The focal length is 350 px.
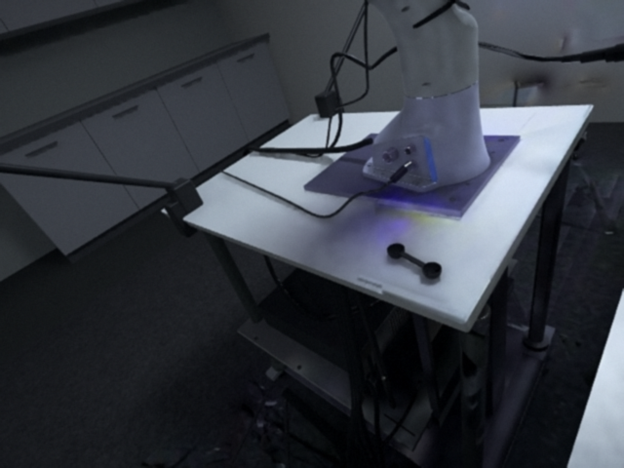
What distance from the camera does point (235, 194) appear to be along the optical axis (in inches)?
32.50

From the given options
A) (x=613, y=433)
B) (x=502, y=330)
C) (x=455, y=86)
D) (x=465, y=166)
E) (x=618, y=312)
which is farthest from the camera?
(x=502, y=330)

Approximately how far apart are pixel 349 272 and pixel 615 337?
289 mm

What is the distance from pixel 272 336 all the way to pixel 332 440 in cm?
35.7

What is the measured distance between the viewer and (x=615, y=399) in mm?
299

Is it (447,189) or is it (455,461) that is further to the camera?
(455,461)

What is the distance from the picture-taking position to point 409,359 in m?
0.86

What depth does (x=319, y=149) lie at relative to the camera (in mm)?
820

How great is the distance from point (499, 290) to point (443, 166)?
0.32 m

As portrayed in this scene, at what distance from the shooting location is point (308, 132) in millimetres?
1037

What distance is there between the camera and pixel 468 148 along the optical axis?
55.4 cm

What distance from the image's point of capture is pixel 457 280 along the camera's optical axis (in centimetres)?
42.3

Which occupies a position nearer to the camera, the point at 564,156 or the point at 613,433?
the point at 613,433

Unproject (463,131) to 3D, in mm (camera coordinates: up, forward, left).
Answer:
(158, 540, -233)

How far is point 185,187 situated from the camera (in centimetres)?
79.0

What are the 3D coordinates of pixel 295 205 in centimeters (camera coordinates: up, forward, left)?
(5.6, 67.9, 3.1)

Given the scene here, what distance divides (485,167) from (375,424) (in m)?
0.56
